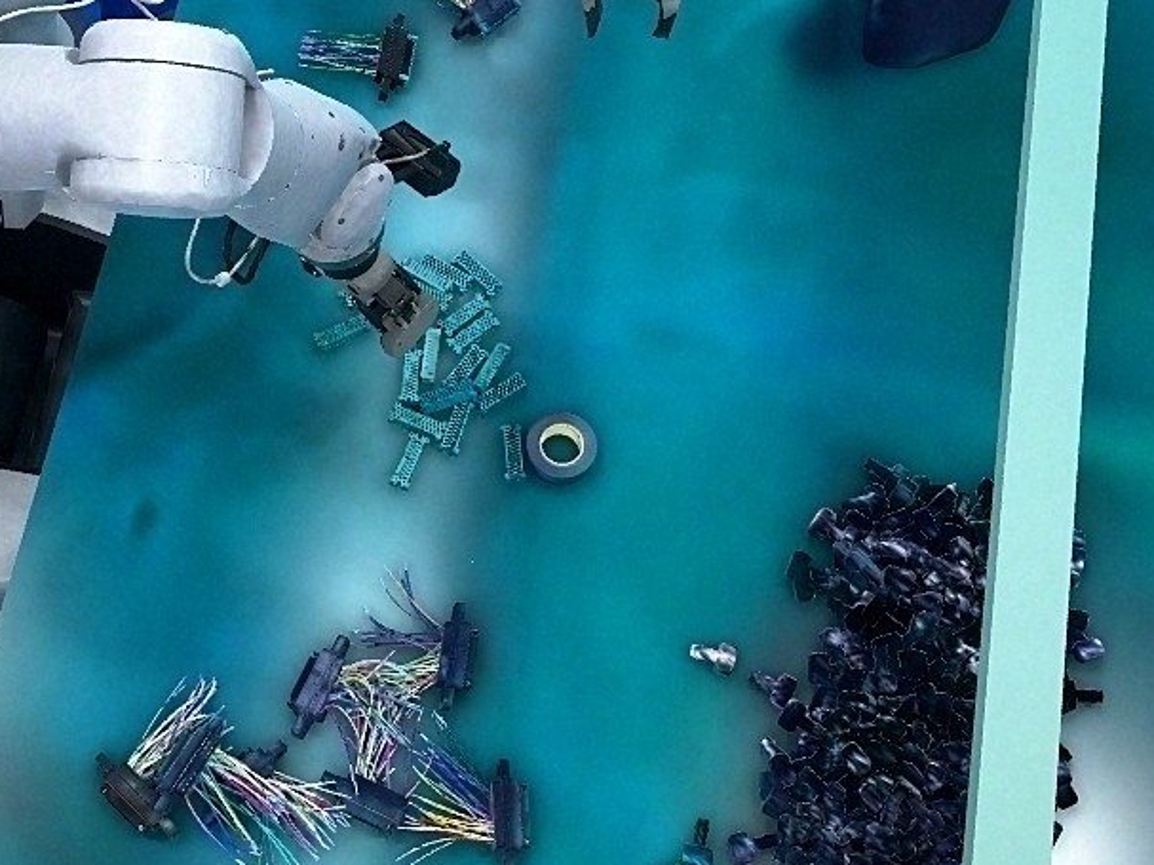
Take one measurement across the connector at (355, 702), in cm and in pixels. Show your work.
Physical span ≈ 11.2 cm
Edge pixels: (306, 665), (412, 745)
Span in pixels = sqrt((412 - 306)^2 + (745 - 665)^2) = 133 px
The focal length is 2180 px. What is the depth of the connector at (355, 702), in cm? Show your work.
Distance = focal length * physical span / span in pixels = 2180 * 11.2 / 133 = 183.6 cm
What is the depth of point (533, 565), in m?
1.899
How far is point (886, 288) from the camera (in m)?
2.040
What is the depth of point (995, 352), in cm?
201.8
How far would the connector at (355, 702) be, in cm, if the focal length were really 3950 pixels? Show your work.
Distance = focal length * physical span / span in pixels = 3950 * 11.2 / 133 = 332.6 cm
